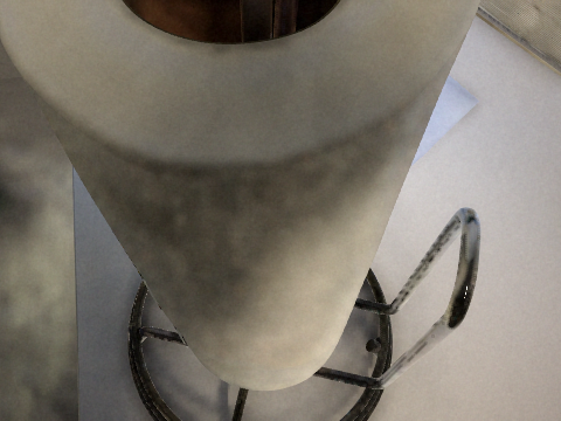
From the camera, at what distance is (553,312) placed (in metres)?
0.42

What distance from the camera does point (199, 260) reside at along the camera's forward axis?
0.457 feet

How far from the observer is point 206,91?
101 mm

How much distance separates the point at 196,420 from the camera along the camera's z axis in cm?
38.4

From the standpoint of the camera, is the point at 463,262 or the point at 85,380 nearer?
the point at 463,262

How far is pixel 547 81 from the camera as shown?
1.611 ft

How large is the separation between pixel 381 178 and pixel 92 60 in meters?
0.06

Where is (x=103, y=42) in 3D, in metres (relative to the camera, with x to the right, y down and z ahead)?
(-0.030, -0.028, 0.105)

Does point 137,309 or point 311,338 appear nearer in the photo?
point 311,338

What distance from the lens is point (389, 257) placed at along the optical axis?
43.1 centimetres

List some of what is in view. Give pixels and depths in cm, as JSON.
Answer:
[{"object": "black wire paper towel stand", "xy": [372, 385], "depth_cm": 35.0}]

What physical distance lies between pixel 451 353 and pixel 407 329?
3.1 centimetres

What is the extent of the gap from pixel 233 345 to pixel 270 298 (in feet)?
0.23

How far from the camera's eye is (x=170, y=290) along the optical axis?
18.2 cm

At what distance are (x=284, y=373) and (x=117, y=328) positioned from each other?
14.7 centimetres

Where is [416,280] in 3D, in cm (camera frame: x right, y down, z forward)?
(6.4, 3.3, 30.2)

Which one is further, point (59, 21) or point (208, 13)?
point (208, 13)

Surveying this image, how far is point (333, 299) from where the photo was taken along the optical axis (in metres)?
0.20
